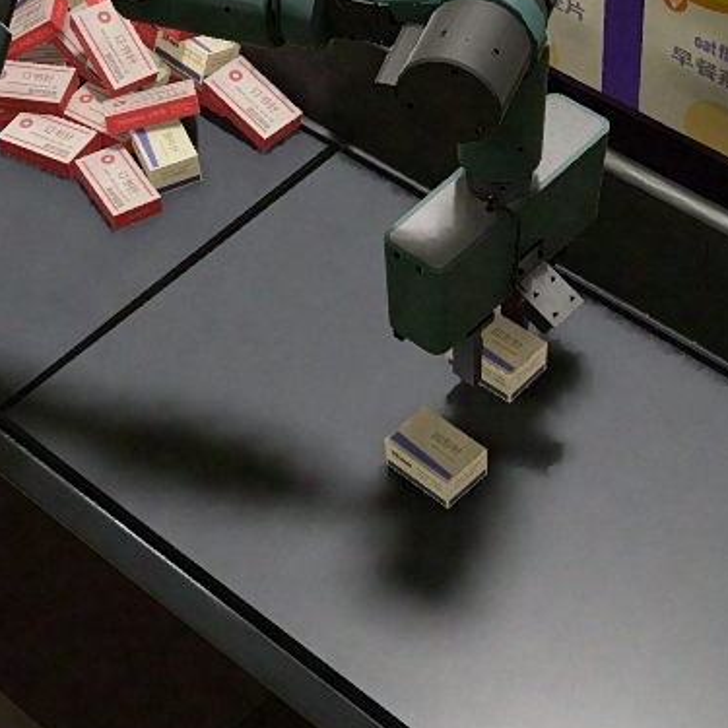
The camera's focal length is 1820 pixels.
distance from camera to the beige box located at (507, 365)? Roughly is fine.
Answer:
113 cm
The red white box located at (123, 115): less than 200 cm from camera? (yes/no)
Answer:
Yes
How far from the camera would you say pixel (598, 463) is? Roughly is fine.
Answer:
115 cm
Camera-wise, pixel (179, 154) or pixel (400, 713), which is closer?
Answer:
Pixel (400, 713)
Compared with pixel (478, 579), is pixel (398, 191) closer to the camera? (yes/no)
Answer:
No
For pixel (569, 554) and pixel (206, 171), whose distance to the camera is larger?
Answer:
Pixel (206, 171)
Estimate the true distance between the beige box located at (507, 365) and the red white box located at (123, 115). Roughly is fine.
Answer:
37 cm
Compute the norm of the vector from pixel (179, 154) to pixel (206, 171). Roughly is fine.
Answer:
3 cm
